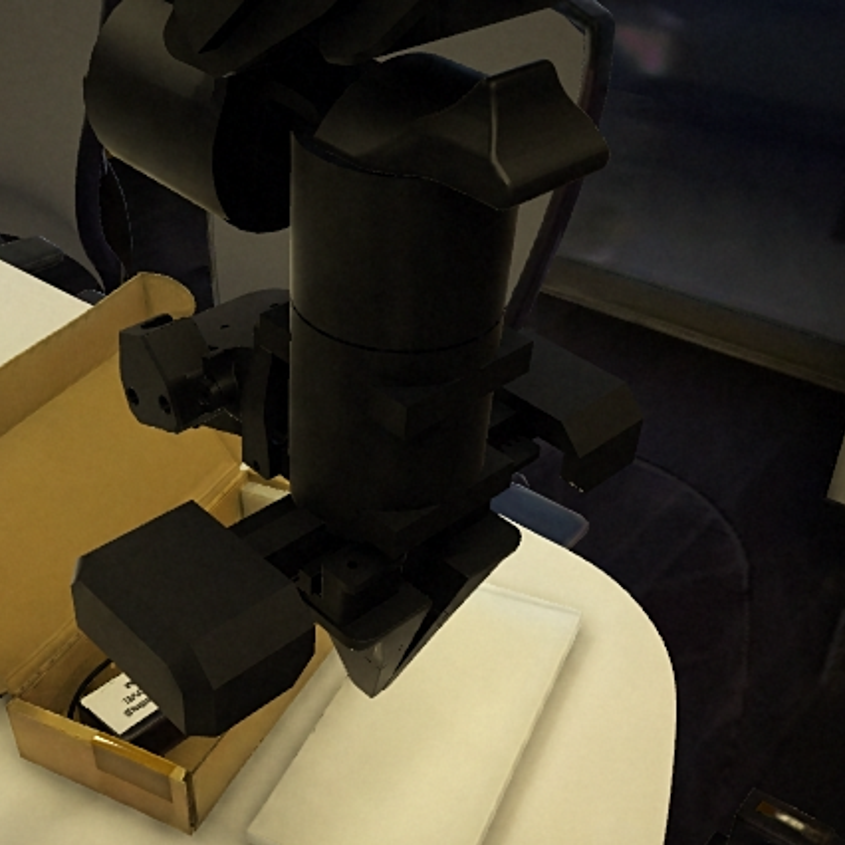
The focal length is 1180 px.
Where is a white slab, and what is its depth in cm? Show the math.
Pixel: (437, 738)
Edge pixels: (337, 691), (513, 771)
Apparent size = √((513 − 337)² + (771 − 691)²) = 193 px
Real size ≈ 11.5 cm
Distance from the camera = focal length × real size / apparent size = 1180 × 11.5 / 193 = 70.3 cm
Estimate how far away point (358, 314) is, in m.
0.285
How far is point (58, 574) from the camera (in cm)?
71.1
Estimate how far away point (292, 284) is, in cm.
30.2
